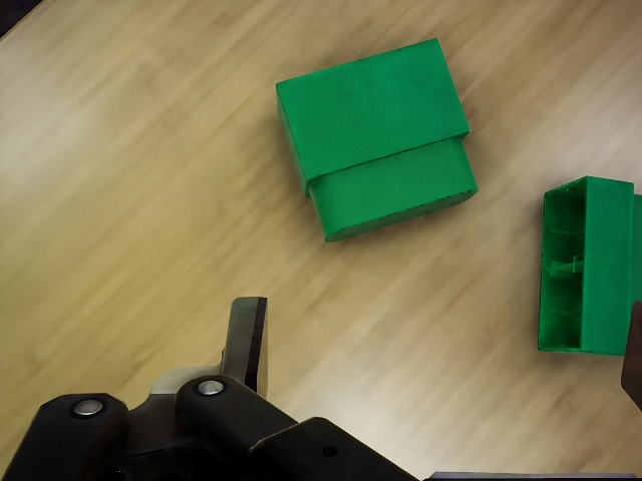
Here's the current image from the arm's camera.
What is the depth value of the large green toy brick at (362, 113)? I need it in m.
0.257

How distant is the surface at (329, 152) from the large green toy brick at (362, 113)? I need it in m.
0.019

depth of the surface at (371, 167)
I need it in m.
0.255

